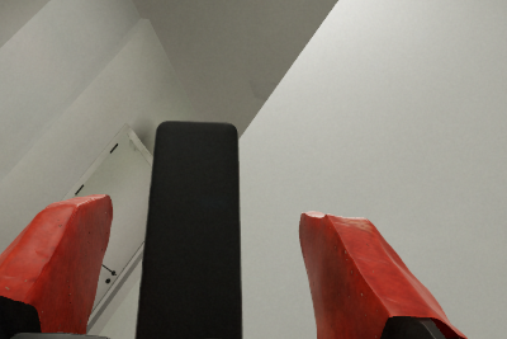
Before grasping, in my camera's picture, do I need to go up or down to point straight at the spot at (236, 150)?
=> up
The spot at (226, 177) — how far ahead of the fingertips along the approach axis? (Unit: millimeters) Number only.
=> 9
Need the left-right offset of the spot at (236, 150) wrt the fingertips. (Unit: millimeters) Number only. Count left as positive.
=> -9
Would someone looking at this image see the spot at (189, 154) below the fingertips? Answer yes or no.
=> no
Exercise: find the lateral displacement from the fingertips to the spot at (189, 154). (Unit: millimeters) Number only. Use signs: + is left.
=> 5
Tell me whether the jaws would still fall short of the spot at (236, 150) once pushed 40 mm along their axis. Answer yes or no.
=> no
